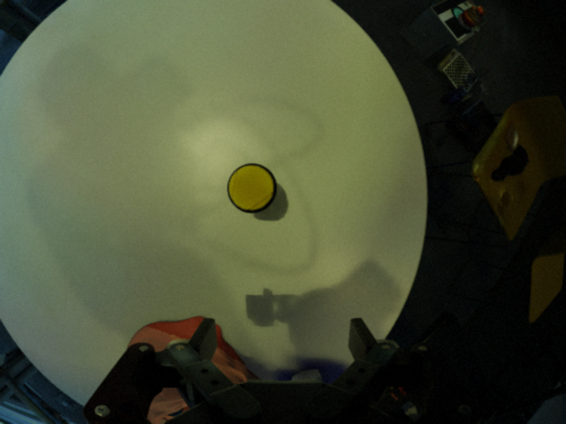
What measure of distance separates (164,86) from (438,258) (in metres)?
1.765

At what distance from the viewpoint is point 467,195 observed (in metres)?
1.534

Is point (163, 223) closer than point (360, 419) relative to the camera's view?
No

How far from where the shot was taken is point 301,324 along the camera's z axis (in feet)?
1.193

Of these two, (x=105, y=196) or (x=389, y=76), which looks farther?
(x=389, y=76)

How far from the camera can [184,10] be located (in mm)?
313

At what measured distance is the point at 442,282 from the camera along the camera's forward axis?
1.561 meters

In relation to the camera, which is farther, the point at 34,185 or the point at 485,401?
the point at 485,401

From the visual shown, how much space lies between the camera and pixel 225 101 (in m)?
0.332

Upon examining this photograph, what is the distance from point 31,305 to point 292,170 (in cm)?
53.3

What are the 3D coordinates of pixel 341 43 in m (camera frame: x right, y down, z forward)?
(0.087, -0.250, 0.338)

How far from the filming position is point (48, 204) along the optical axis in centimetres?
31.5

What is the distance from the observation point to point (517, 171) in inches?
30.08

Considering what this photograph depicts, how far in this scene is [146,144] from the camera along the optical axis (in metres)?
0.326

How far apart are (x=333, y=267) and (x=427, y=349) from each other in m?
0.257

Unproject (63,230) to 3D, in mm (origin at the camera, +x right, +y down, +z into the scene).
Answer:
(-344, 30, 321)

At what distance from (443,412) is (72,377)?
1.967 ft
